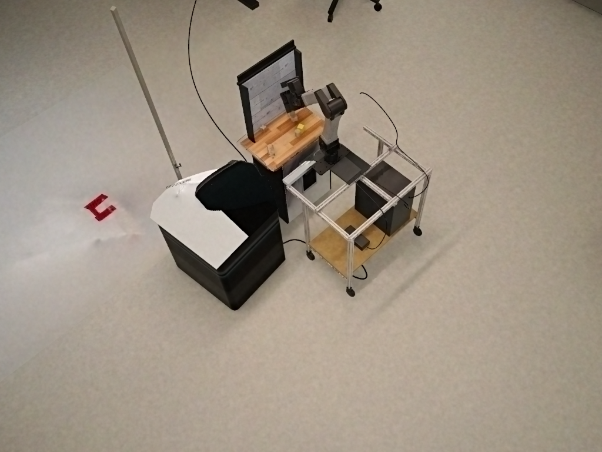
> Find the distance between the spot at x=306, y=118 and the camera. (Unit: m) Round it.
Close to 2.8 metres.
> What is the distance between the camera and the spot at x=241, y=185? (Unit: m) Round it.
Its depth is about 2.6 metres.
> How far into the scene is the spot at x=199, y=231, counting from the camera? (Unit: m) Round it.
Approximately 2.6 metres.
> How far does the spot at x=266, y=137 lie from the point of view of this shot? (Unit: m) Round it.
2.8 metres.
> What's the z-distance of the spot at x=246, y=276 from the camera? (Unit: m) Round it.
The camera is 2.8 metres from the spot at x=246, y=276.
